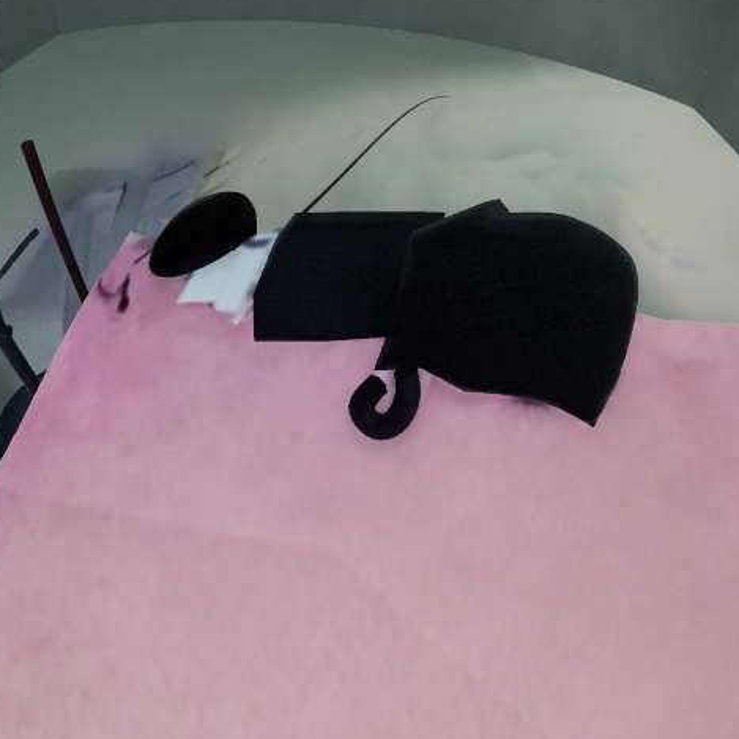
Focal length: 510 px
whether the spot at (607, 274) is farther from the viewer than the black elongated block near (315, 274)
=> yes
whether the spot at (588, 268) is farther from the viewer than the spot at (599, 391)
=> yes
whether the spot at (374, 426) is farther from the viewer than the spot at (382, 285)
=> no
How far does the camera sit from the black bag near (552, 339)? Round it.
=> 56 centimetres
